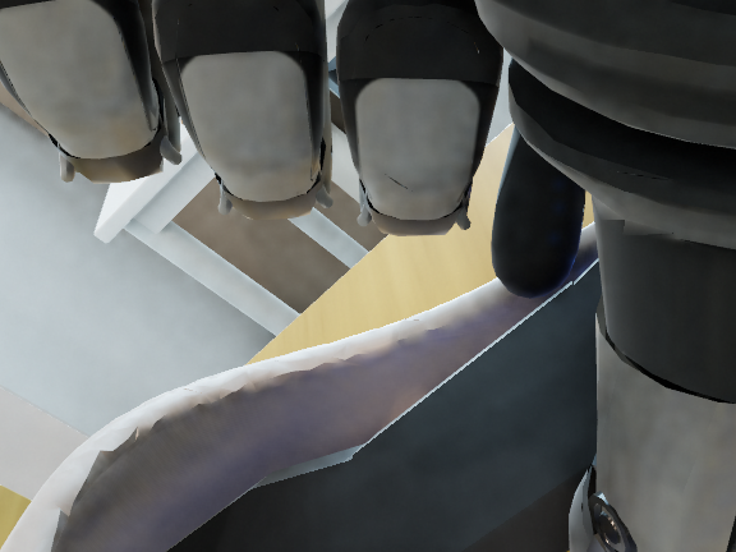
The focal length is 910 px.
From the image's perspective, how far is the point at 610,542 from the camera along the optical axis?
75 millimetres

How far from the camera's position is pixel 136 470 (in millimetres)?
158

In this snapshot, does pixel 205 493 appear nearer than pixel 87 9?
No

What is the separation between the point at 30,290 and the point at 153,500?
148.6 centimetres

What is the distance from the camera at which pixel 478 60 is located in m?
0.070

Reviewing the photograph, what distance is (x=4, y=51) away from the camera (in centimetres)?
7.4

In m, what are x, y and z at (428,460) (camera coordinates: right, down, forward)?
(0.008, 0.025, 0.125)

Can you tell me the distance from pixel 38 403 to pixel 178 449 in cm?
133.0

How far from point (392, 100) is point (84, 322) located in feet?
5.335

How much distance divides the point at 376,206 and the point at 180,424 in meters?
0.071

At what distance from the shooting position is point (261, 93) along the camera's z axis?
0.247 feet

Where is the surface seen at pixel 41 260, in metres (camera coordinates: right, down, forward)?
(-0.591, -0.029, 1.645)

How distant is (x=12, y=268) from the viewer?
5.133ft

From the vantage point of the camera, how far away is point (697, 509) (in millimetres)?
64

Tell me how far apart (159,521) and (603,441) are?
135 mm

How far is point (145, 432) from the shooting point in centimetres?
14.4

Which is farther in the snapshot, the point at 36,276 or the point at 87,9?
the point at 36,276

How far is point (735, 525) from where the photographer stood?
65 mm

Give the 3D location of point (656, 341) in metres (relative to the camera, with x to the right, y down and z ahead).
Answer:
(0.018, 0.004, 0.056)

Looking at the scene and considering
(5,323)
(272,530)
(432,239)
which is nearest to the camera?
(272,530)

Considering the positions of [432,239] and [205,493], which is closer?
[205,493]

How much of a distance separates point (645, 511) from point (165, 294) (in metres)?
1.870

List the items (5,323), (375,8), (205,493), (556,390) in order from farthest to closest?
1. (5,323)
2. (205,493)
3. (556,390)
4. (375,8)
